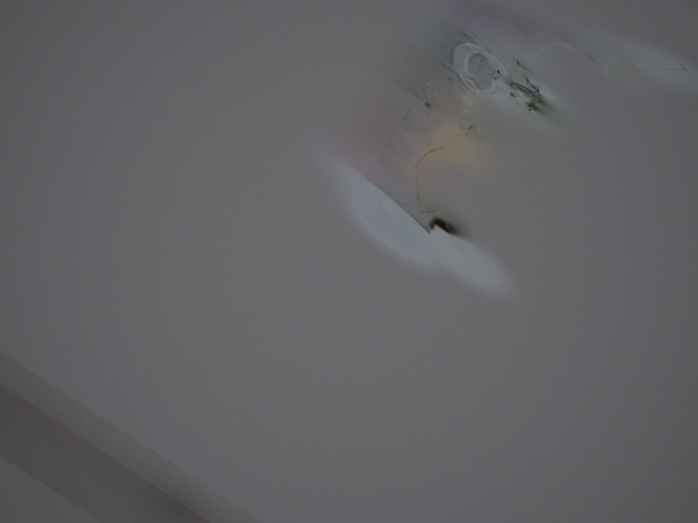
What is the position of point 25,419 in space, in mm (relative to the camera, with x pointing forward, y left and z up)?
(1378, 535, -261)

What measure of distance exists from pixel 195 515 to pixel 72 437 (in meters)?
0.246

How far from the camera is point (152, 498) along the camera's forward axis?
4.573 feet

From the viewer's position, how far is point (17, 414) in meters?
1.376

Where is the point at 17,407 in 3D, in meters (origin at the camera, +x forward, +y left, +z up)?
(1.383, 0.551, -0.242)

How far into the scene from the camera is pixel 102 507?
4.430 ft

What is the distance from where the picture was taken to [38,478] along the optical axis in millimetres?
1332

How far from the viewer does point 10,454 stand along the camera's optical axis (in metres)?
1.335

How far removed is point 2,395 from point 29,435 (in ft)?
0.274

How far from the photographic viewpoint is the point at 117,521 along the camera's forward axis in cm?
134.8

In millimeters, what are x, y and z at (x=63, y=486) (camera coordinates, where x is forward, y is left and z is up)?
(1342, 461, -363)

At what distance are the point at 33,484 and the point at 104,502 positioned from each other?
118 mm

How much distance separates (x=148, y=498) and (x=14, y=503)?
23.9 cm

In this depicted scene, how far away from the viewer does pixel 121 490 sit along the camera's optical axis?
1.379 m

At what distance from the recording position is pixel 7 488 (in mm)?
1394

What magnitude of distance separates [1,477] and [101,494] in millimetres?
172

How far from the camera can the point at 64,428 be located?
1.398 m

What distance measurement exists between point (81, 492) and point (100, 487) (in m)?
0.032
